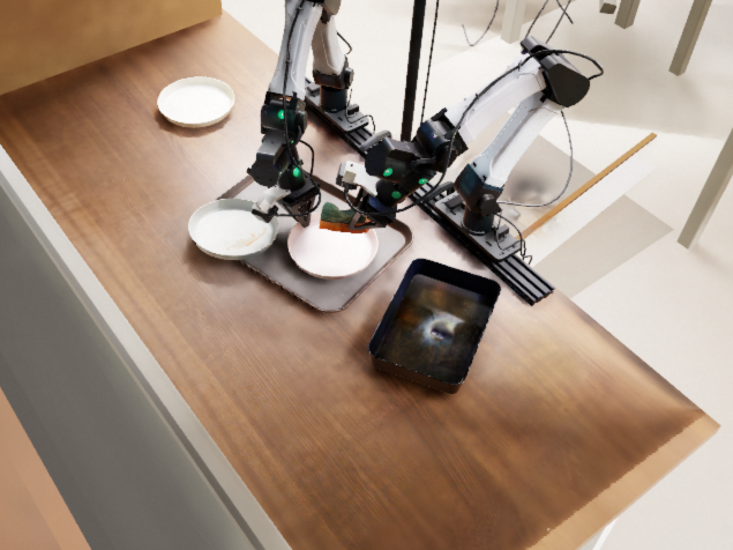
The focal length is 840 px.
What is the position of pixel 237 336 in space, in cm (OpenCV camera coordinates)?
(-24.5, 11.7, 158.0)

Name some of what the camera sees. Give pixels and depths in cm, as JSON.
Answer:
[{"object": "black container", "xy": [438, 309], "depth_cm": 163.7}, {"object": "white plate", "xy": [194, 103], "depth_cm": 204.5}, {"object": "pale green plate", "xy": [224, 236], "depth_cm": 173.1}]

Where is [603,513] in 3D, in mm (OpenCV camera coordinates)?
(383, 387, 1369)

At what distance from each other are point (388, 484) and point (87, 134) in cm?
112.6

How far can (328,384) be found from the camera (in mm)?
1516

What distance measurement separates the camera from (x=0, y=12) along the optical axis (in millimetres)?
1919

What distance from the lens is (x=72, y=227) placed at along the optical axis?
1757 mm

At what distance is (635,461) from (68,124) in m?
1.46

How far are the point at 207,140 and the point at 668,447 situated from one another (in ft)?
3.92

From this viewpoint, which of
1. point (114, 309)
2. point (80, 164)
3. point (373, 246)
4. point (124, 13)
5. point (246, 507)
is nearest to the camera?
point (246, 507)

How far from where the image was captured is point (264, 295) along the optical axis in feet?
5.42

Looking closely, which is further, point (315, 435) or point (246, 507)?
point (315, 435)

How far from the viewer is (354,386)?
1.51 meters

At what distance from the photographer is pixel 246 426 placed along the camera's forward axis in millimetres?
1450

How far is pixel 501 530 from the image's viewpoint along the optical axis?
1.34 m

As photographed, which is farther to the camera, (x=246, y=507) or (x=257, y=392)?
(x=257, y=392)

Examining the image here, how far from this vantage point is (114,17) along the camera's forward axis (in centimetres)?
211.5

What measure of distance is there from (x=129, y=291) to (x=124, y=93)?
0.66 metres
